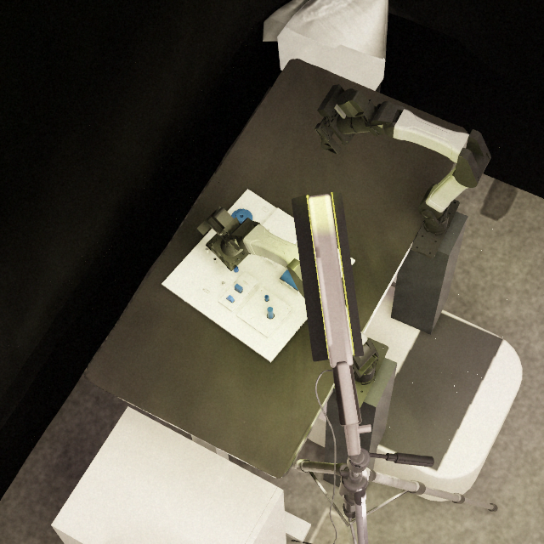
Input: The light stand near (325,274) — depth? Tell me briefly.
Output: Around 8.3 ft.
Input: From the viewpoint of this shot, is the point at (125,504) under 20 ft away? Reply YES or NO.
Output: YES
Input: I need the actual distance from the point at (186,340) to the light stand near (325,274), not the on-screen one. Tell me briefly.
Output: Approximately 2.6 ft.
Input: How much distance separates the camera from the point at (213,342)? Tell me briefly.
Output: Close to 10.5 ft.
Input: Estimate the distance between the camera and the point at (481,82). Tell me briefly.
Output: About 15.1 ft from the camera.
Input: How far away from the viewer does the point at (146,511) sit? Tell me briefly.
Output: Roughly 10.6 ft from the viewpoint.
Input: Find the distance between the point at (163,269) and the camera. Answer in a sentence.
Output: Its depth is about 10.8 ft.
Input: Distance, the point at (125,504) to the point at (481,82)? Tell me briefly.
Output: roughly 7.5 ft
